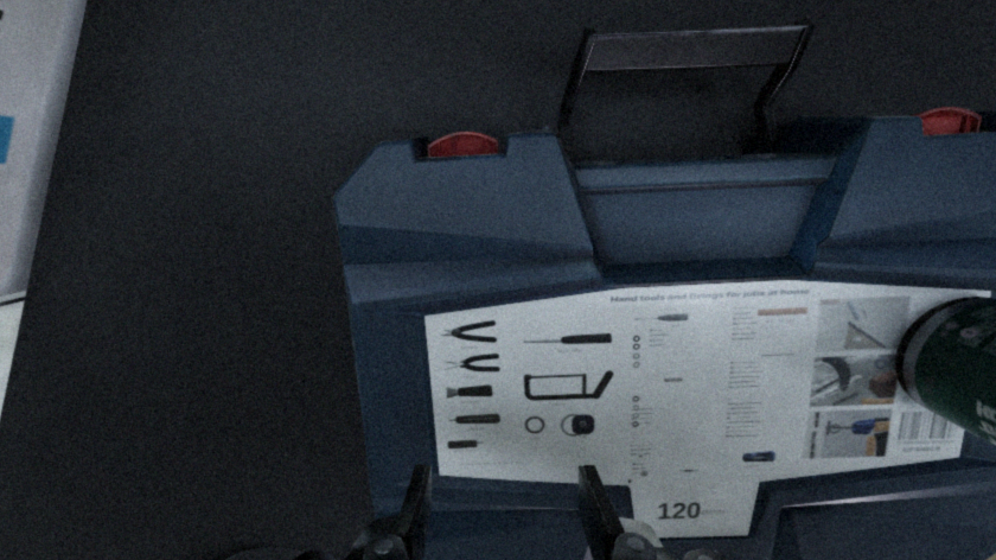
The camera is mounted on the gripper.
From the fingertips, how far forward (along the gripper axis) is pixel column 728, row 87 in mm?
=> 100 mm
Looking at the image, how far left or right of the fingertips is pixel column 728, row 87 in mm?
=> 157 mm to the right
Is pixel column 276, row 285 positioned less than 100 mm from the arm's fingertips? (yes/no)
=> no
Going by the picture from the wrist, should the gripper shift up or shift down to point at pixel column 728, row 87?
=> up
